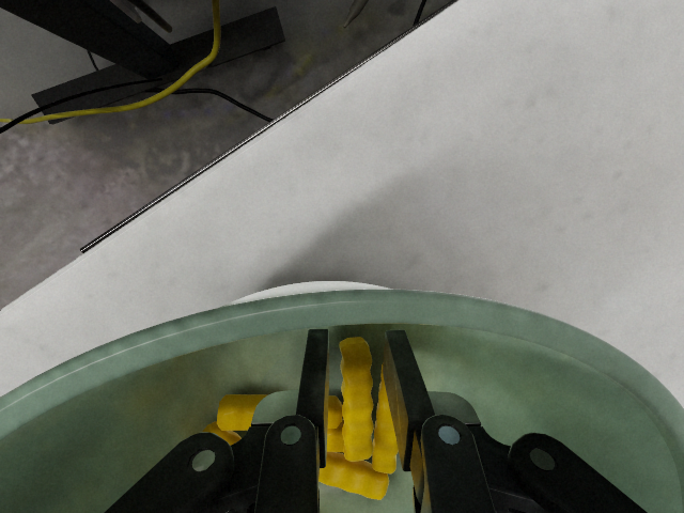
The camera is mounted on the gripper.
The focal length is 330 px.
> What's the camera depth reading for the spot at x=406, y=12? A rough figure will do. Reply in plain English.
From where the picture was taken, the spot at x=406, y=12 is about 88 centimeters away.
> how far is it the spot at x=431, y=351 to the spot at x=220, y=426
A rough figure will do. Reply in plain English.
Measured in 3D, the distance from the spot at x=431, y=351 to the spot at x=220, y=426 is 9 centimeters.
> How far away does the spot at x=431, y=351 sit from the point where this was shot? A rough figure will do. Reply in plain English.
As far as I can tell, the spot at x=431, y=351 is 13 centimeters from the camera.
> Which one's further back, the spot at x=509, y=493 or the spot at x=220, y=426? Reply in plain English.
Depth comparison of the spot at x=509, y=493 and the spot at x=220, y=426: the farther is the spot at x=220, y=426.
